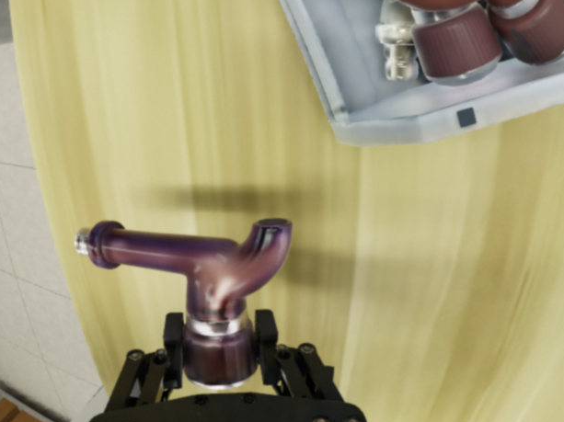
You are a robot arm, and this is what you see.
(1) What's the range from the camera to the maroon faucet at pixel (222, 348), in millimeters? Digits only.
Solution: 149
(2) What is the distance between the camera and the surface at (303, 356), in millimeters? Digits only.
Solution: 147
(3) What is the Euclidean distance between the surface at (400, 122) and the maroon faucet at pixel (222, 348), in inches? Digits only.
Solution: 4.4
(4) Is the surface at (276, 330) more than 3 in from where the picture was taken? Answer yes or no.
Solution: Yes.
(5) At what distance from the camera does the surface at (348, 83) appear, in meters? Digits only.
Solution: 0.191
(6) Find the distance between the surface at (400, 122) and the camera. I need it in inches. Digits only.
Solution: 5.6
